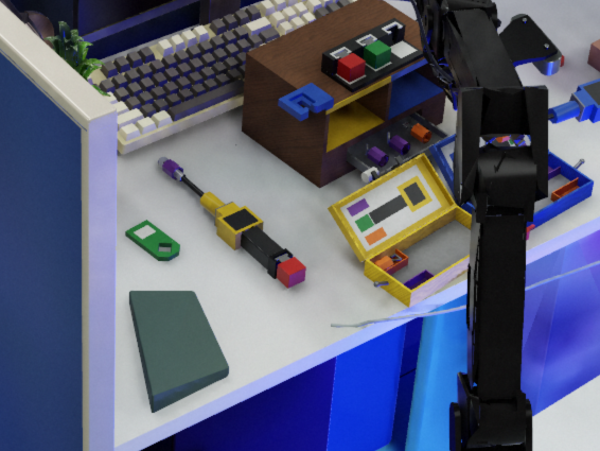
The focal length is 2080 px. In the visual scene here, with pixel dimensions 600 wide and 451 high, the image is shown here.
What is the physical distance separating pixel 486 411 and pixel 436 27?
1.344ft

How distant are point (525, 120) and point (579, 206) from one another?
564 mm

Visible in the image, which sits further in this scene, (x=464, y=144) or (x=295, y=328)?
(x=295, y=328)

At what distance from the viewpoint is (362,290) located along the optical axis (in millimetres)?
2426

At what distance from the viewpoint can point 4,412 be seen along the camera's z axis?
234.0cm

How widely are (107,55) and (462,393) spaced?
33.79 inches

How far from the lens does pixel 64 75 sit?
1.947 m

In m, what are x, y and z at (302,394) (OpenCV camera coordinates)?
(0.003, 0.215, 2.656)

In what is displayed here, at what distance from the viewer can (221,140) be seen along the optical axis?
2.625m

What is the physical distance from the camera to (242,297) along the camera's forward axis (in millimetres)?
2403

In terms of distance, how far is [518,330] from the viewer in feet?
6.794

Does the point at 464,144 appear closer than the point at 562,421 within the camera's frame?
Yes

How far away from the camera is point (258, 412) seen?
2617mm

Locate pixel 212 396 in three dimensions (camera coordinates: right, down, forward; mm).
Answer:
(-96, 187, 2277)

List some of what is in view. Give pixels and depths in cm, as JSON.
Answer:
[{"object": "green tag", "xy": [147, 232], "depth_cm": 246.8}, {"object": "black rack", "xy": [393, 38], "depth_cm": 259.2}, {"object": "yellow case", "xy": [436, 259], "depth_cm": 246.9}, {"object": "red block", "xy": [293, 269], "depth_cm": 240.7}]

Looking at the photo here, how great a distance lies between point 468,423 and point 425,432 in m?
1.071

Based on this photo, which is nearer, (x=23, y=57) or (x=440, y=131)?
(x=23, y=57)

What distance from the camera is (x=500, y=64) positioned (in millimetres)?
2060
